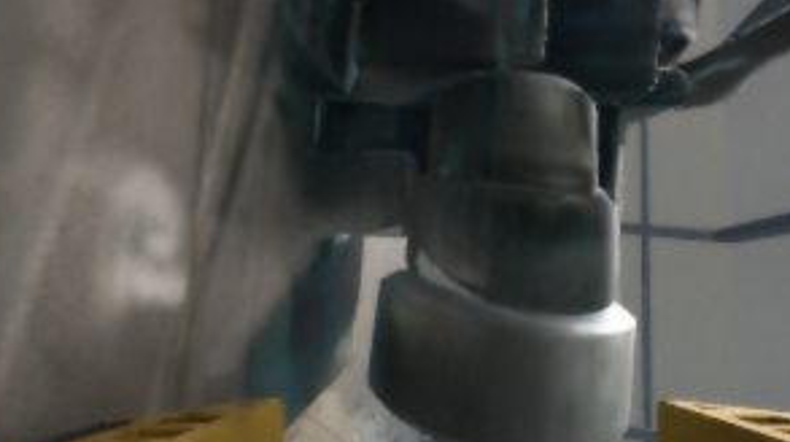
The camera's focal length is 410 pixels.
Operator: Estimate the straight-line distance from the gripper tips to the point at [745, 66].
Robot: The point at [745, 66] is 126 mm away.
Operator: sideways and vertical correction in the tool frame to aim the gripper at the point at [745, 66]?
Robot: The gripper should go 80 mm right and 97 mm up.
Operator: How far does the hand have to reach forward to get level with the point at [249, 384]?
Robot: Still 19 mm.
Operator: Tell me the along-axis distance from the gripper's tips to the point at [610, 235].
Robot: 16 mm.
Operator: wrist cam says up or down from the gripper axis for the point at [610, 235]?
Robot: Up, as the camera sees it.
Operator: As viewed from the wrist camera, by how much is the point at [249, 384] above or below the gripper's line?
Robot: 2 mm up in the wrist view.
